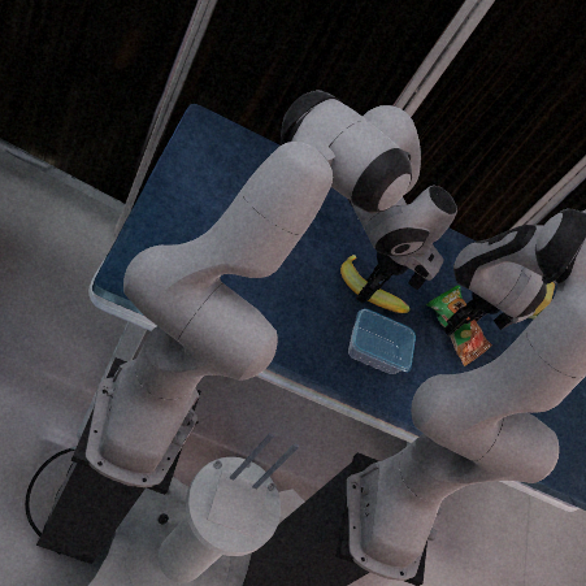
- camera proximity the spot at pixel (503,199) vs the spot at pixel (524,385): the spot at pixel (524,385)
- range to the spot at pixel (168,46): 1.94 m
- true distance the spot at pixel (486,25) to the spot at pixel (347,34): 0.31 m
- the spot at pixel (347,34) depth (from camera): 1.77 m
